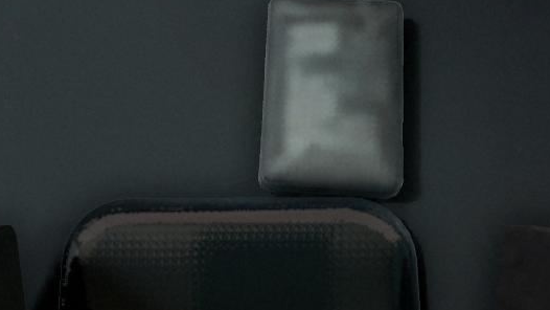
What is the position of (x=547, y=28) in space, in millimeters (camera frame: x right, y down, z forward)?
(37, -17, 101)

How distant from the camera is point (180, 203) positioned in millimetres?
90

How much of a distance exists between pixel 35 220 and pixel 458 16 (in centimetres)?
6.2

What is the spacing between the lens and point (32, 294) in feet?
0.296

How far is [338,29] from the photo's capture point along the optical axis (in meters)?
0.095

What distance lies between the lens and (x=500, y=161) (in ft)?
0.315

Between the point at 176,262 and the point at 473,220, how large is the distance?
1.47 inches

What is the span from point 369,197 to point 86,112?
38 mm

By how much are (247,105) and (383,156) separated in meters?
0.020

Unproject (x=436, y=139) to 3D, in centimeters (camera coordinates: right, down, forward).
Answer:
(2.1, -0.2, 9.7)

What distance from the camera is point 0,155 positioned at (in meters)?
0.095

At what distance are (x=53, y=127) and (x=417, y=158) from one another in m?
0.047

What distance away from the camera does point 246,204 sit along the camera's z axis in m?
0.090

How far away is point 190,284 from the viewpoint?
8.7cm

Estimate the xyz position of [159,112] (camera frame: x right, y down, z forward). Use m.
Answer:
(-0.015, -0.006, 0.097)

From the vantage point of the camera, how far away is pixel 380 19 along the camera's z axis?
9.5cm

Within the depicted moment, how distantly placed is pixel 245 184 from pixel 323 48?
2.0 centimetres

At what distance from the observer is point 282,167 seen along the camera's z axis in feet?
0.294
